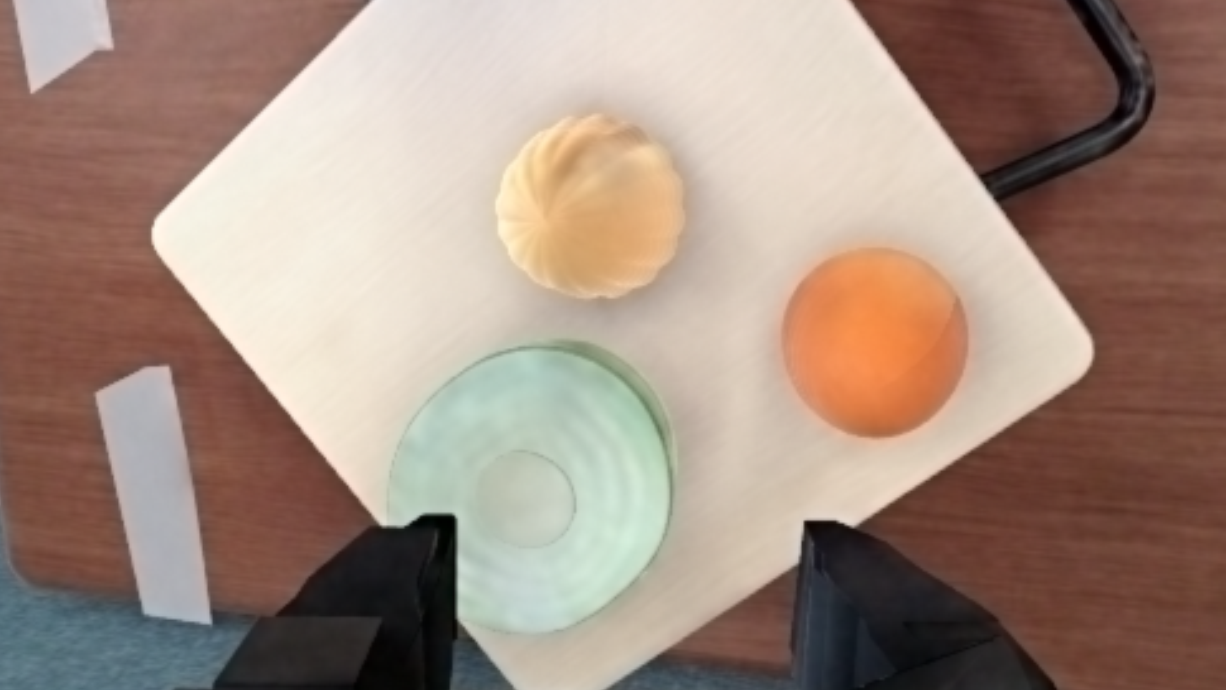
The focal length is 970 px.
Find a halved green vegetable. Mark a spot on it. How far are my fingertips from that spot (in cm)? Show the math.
Where the fingertips would meet: at (630, 577), depth ≈ 14.6 cm
Halved green vegetable: at (562, 544), depth ≈ 18.0 cm
Forward = object depth - fingertip depth = 18.0 - 14.6 = 3.4 cm
Right of the fingertips ≈ -1.4 cm
Down from the fingertips ≈ 0.1 cm
Straight-line distance = √(forward² + right² + down²) = √(3.4² + (-1.4)² + 0.1²) = 3.7 cm
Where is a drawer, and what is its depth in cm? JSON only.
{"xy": [1095, 145], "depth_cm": 23.4}
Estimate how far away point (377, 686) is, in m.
0.101
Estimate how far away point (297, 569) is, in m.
0.349
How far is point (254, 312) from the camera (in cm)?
21.6
